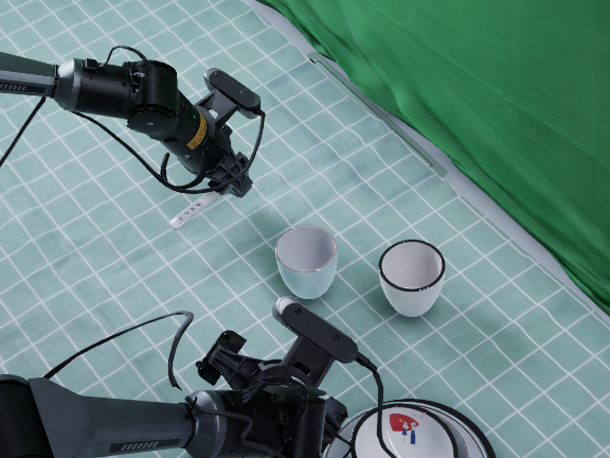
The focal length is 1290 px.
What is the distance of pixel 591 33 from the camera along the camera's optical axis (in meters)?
1.303

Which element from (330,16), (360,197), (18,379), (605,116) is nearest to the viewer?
(18,379)

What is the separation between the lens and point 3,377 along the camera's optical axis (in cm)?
97.3

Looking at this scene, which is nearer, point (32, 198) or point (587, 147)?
point (587, 147)

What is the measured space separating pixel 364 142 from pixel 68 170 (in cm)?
39.5

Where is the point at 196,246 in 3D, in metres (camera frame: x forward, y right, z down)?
(1.607, -0.136, 0.022)

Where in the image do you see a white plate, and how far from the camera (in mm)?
(474, 428), 1392 mm

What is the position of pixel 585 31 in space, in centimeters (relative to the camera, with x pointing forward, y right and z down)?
(131.0, 28.6, -20.1)

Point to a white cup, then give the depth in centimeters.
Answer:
(408,281), 153.7 centimeters

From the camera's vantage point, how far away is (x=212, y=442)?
1027 mm

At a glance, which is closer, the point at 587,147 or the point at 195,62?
the point at 587,147

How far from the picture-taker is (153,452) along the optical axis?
1427 mm

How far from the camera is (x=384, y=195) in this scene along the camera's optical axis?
5.390 feet

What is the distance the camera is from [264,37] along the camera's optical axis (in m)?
1.853

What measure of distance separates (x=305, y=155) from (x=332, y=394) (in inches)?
14.60

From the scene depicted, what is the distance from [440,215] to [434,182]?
0.054 m

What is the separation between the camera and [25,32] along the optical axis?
189.4 cm

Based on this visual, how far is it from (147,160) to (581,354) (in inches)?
24.59

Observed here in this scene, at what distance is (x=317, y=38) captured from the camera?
1.822 meters

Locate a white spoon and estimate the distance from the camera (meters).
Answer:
(185, 214), 1.573 meters
